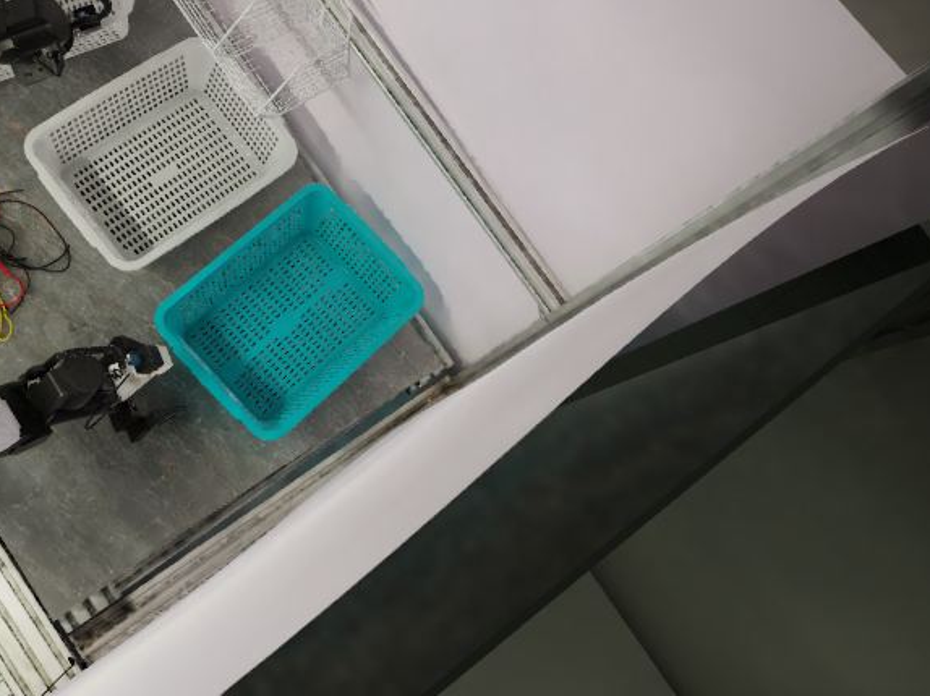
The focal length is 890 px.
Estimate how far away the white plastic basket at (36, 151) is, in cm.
139.1
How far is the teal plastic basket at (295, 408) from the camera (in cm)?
139.5
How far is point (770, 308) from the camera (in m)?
2.547
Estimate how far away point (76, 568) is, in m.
1.297
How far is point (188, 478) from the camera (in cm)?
136.0
